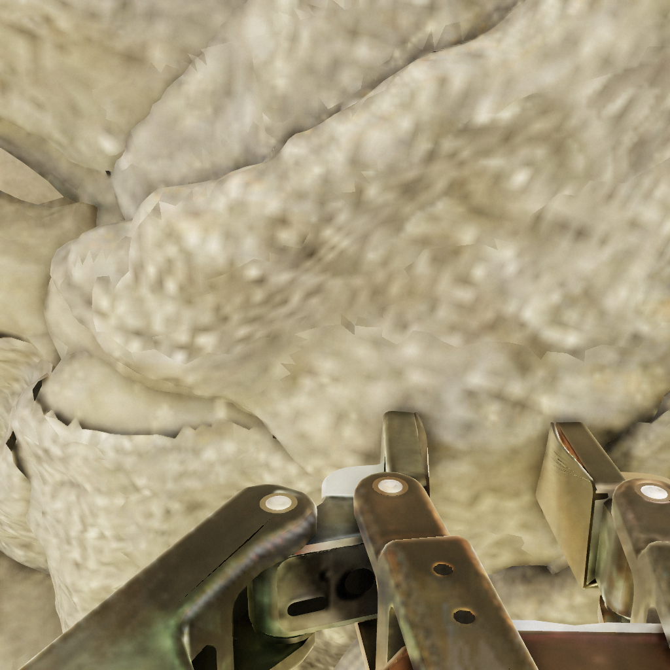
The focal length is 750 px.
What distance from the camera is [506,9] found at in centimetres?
12.1

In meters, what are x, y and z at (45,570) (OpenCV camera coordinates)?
(-0.104, 0.084, 0.269)

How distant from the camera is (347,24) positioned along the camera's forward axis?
0.13m

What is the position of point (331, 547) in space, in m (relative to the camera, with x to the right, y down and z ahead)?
(-0.001, 0.033, 0.117)

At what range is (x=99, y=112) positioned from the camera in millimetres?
156

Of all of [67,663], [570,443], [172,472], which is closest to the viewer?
[67,663]

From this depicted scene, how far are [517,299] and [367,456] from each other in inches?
1.98

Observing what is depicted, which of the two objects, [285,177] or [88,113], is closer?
[285,177]

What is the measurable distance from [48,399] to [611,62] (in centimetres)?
13.3

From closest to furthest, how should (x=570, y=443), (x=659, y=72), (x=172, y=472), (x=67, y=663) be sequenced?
(x=67, y=663) → (x=659, y=72) → (x=570, y=443) → (x=172, y=472)

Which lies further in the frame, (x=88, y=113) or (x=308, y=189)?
(x=88, y=113)

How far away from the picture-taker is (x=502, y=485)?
169 mm

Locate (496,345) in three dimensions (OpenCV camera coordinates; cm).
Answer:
(3.2, 0.2, 15.0)

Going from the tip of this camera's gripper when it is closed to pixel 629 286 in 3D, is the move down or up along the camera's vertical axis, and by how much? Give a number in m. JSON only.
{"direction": "up", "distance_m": 0.034}

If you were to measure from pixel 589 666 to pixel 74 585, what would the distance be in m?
0.15

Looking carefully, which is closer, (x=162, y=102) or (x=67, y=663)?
(x=67, y=663)

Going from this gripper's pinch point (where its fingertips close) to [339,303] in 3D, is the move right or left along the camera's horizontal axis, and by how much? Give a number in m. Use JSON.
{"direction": "left", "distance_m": 0.030}

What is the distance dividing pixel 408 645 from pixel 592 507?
0.193 feet

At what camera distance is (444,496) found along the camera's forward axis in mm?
169

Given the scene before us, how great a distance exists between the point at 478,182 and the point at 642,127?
0.088 ft

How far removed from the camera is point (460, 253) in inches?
5.38

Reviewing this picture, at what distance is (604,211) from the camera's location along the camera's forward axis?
13.2cm

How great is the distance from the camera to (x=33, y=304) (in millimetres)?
176

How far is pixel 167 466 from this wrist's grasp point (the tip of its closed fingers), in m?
0.07

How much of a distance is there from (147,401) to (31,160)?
0.252 feet

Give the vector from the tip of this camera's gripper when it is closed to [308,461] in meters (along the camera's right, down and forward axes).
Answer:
(-0.037, 0.004, 0.002)

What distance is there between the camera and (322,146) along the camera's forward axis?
0.12 m
